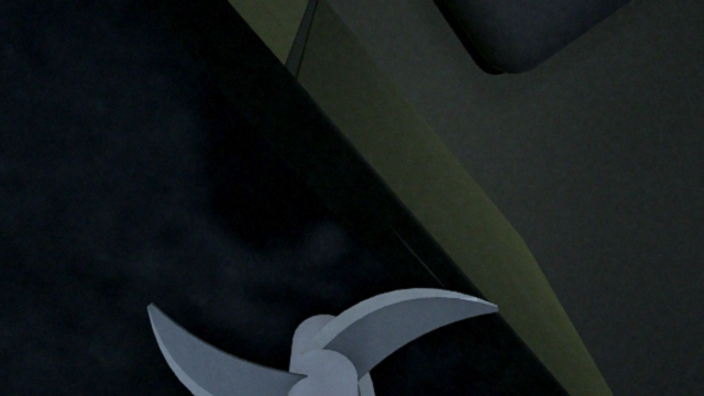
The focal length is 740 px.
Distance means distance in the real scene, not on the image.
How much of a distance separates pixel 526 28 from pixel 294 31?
314 mm

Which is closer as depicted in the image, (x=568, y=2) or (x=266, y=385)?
(x=266, y=385)

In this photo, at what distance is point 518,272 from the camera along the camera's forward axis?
65.3cm

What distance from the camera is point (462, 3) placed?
71.9 centimetres

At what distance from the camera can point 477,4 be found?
2.334 feet

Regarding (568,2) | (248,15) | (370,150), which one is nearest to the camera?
(248,15)

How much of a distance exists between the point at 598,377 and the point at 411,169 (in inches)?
10.68

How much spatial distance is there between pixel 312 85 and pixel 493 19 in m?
0.36

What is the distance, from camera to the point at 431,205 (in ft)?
1.59

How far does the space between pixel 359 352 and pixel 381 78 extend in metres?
0.65

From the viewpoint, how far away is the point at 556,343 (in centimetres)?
54.7

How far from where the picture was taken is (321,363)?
0.13 meters

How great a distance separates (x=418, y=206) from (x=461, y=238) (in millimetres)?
72

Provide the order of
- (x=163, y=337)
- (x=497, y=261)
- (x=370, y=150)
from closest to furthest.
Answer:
(x=163, y=337) → (x=370, y=150) → (x=497, y=261)

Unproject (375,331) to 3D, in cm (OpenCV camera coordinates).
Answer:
(0.4, 2.5, 13.5)

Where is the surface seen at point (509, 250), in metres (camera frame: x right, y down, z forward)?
(0.153, 0.051, 0.715)

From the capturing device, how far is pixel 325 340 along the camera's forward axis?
5.35 inches

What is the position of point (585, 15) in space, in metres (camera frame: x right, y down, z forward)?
(0.227, -0.177, 0.715)

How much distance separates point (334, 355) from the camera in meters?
0.14

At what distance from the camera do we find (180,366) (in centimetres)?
12.8

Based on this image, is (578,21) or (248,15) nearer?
(248,15)

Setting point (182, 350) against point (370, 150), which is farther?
point (370, 150)

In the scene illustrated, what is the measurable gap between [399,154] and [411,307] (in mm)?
388
